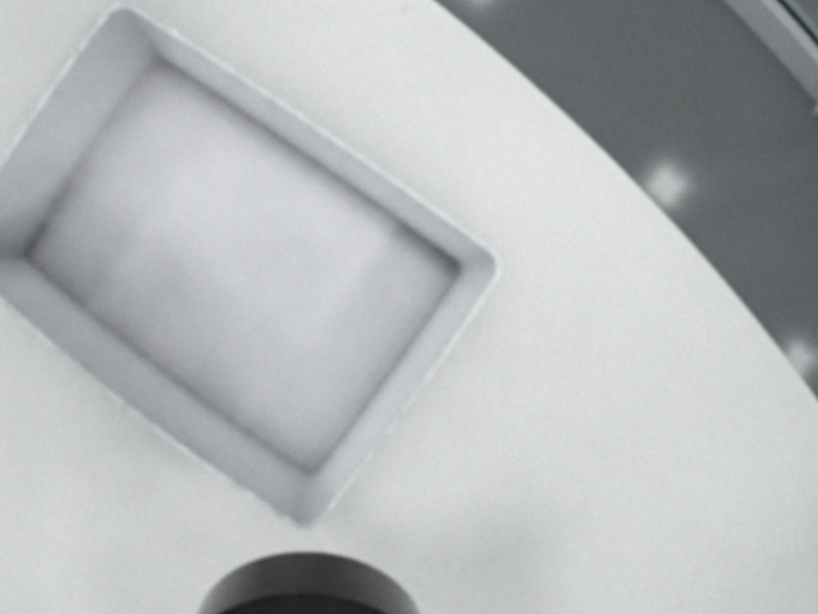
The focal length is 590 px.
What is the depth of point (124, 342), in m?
0.220
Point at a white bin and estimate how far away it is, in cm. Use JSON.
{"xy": [288, 280], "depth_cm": 22.5}
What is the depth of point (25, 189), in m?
0.199
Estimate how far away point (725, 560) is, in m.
0.218
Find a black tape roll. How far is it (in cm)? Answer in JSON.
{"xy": [386, 605], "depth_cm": 10.0}
